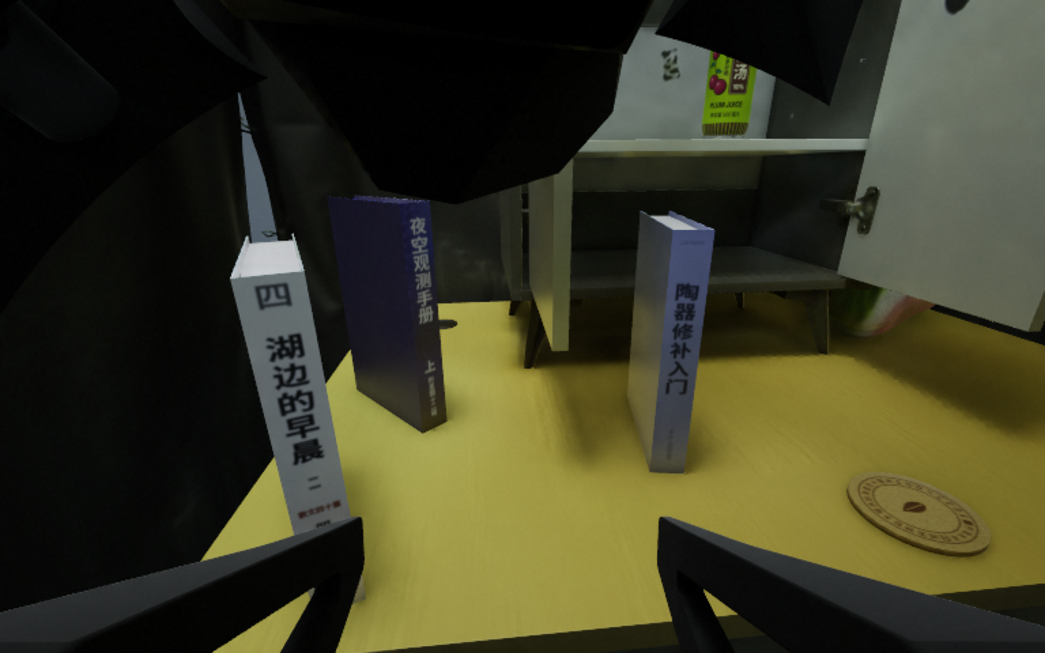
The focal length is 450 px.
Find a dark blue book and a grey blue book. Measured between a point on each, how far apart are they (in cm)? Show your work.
Dark blue book: at (408, 374), depth ≈ 52.3 cm
Grey blue book: at (664, 308), depth ≈ 40.8 cm
Offset across the image ≈ 27.2 cm
Depth offset = 52.3 − 40.8 = 11.5 cm
Straight-line distance = √(offset across the image² + depth offset²) = √(27.2² + 11.5²) = 29.5 cm
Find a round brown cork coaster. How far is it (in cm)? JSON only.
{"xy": [938, 531], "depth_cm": 38.0}
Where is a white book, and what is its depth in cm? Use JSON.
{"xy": [278, 313], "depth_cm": 24.8}
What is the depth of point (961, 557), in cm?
36.2
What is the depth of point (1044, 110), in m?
0.434
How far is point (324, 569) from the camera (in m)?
0.095
